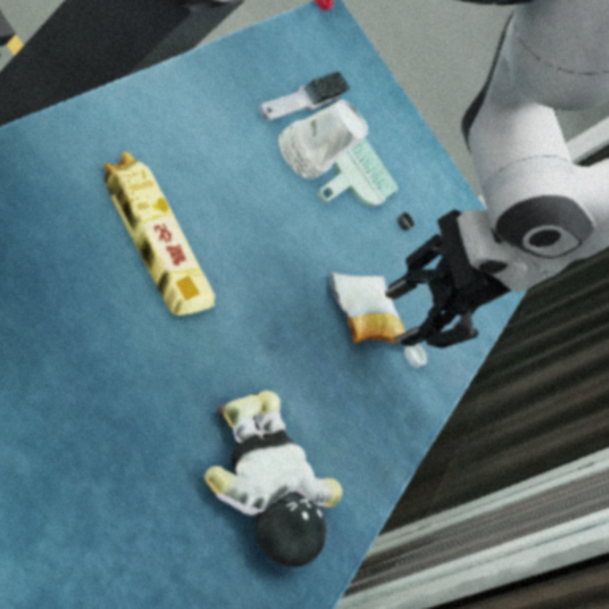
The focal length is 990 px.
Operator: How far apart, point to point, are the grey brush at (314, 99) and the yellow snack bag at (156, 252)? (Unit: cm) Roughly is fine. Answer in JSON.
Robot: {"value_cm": 48}
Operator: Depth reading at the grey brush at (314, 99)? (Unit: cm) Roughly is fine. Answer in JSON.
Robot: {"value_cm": 142}
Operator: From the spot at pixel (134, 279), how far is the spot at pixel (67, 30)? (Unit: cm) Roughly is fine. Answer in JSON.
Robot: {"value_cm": 58}
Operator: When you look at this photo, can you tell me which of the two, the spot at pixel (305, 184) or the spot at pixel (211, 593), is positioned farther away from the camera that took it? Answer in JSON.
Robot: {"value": "spot at pixel (305, 184)"}
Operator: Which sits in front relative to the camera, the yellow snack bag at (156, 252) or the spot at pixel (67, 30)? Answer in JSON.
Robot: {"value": "yellow snack bag at (156, 252)"}
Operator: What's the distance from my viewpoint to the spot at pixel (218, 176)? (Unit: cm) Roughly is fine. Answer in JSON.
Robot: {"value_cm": 120}
